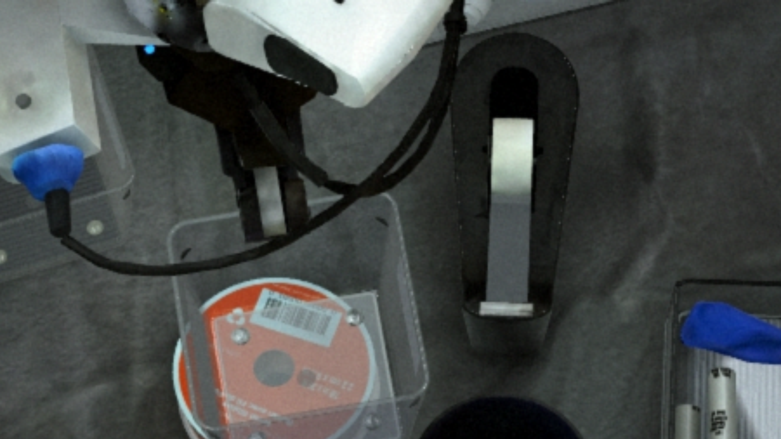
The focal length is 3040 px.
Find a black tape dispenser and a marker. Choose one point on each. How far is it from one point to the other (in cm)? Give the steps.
Black tape dispenser: pixel (514, 75), depth ~ 152.0 cm
Marker: pixel (722, 432), depth ~ 146.3 cm
Gap in the image plane ~ 20.1 cm
Depth gap = 152.0 - 146.3 = 5.7 cm
Total distance = sqrt(gap in the image plane**2 + depth gap**2) = sqrt(20.1**2 + 5.7**2) = 20.9 cm
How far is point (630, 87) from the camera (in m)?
1.570
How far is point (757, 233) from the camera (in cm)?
153.3
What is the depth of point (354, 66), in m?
1.102
